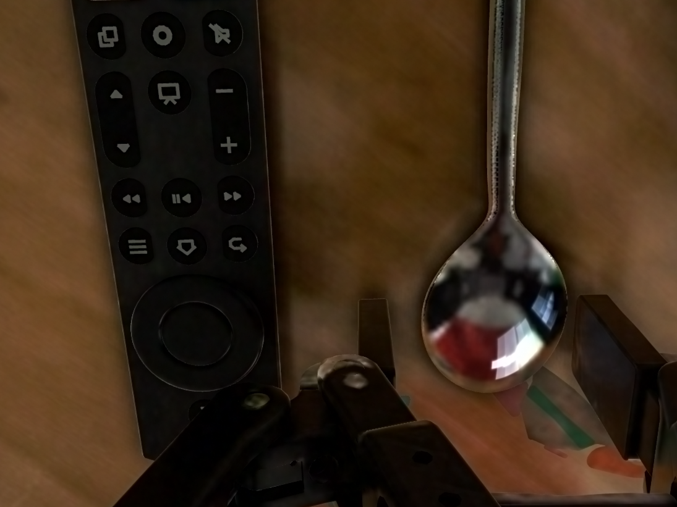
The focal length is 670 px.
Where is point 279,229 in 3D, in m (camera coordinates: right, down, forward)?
(-0.015, -0.006, 0.164)

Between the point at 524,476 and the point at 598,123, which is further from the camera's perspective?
the point at 524,476

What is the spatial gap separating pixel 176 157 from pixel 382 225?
52 millimetres

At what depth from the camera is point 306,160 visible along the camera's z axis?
15.8cm

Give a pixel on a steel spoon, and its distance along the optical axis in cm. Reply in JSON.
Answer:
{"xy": [514, 318], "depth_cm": 15.4}

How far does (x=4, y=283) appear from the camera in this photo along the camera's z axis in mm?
172

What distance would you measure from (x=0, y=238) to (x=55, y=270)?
16 mm

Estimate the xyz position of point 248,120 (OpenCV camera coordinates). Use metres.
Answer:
(-0.019, -0.028, 0.139)

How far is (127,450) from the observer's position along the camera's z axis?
0.188 m

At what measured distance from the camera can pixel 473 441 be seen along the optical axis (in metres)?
0.182

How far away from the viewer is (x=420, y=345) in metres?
0.173

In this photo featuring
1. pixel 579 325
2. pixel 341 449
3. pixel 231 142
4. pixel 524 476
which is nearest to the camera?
pixel 341 449

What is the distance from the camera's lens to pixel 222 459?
0.100m

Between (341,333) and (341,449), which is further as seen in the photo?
(341,333)

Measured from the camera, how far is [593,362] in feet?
0.495

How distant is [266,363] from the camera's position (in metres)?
0.160
